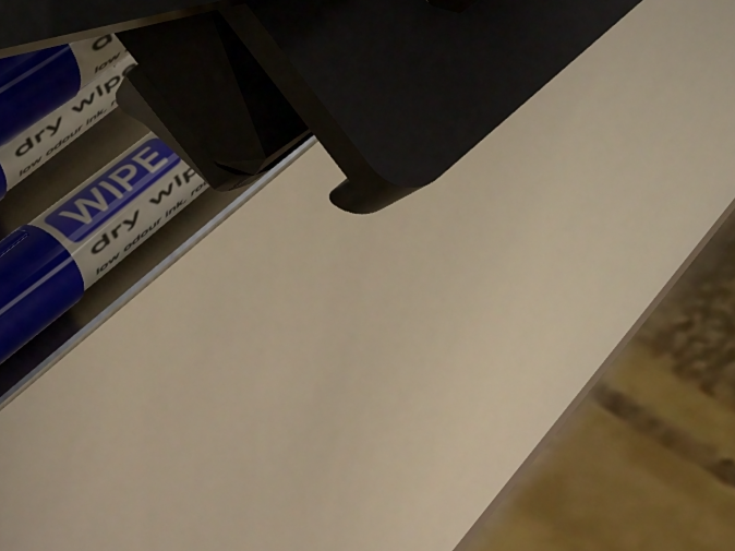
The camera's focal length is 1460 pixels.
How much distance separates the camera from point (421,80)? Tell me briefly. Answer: Around 163 mm.
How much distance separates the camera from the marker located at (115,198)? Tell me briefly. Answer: Around 298 mm.
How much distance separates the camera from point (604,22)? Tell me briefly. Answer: Around 176 mm.
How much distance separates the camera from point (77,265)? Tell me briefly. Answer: Around 290 mm.
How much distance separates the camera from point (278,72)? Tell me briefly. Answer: Around 159 mm.
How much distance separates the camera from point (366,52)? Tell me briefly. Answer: Around 161 mm.
